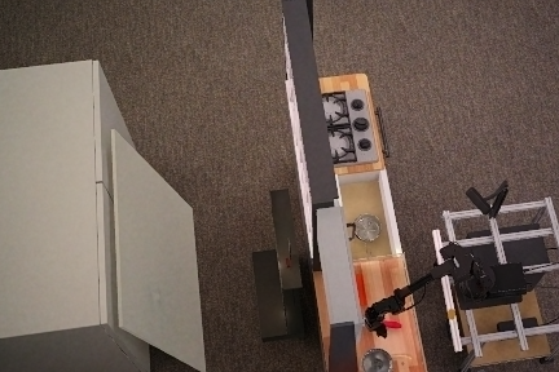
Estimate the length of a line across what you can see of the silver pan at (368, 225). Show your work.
Physical size ≈ 9.6 cm
Edge pixels: (357, 217), (377, 237)
Apparent size = √((377 − 357)² + (237 − 217)²) = 28 px
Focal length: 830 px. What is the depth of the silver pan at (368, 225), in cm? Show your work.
Depth = focal length × physical size / apparent size = 830 × 9.6 / 28 = 284.6 cm
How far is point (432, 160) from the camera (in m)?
3.37
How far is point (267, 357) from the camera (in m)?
3.01
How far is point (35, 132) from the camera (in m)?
2.58
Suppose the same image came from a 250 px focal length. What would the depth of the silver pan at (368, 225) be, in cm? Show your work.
Depth = focal length × physical size / apparent size = 250 × 9.6 / 28 = 85.7 cm
